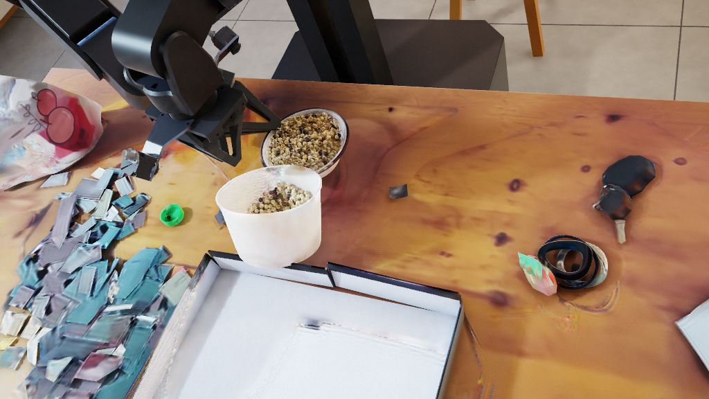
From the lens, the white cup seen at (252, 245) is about 67.6 centimetres away.
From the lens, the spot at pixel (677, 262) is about 61.5 centimetres away.
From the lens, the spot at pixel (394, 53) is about 163.2 centimetres away.
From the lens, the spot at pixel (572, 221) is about 67.1 centimetres away.
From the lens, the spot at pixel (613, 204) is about 65.6 centimetres away.
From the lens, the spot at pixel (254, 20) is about 230.2 centimetres away.
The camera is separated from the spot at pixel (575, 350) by 59.4 centimetres.
